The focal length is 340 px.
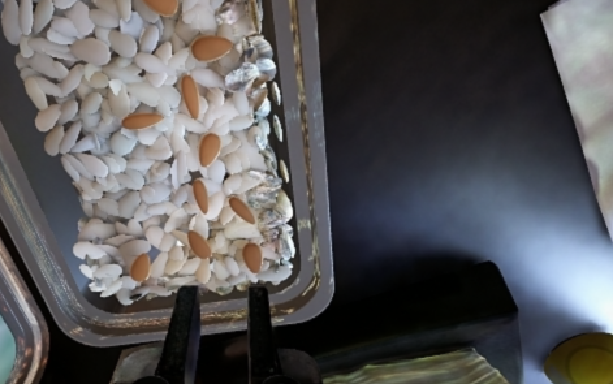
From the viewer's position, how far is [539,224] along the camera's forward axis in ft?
0.828

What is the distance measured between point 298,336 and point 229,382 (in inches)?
2.26

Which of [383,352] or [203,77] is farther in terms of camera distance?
[383,352]

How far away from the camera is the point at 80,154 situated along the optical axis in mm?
136

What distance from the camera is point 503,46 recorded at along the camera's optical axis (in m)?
0.199

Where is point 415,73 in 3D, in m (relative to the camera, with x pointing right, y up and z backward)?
(0.054, 0.063, -0.196)

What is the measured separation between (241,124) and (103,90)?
0.060 metres

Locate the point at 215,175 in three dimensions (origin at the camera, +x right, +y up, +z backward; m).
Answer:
(-0.042, 0.008, -0.145)

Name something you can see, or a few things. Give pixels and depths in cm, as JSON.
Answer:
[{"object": "pumpkin seeds", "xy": [68, 48], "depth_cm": 12.1}]

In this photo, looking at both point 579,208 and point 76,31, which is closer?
point 76,31

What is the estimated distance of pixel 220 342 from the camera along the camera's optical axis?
24.8 cm

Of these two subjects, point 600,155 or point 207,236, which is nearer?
point 207,236

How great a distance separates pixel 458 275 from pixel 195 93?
0.211m

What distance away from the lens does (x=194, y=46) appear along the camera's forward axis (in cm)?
12.0

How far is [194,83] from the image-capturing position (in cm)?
12.6

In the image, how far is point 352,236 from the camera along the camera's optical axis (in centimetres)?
23.1

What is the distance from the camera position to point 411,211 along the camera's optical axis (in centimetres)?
23.1

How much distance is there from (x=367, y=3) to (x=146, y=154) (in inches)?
5.13
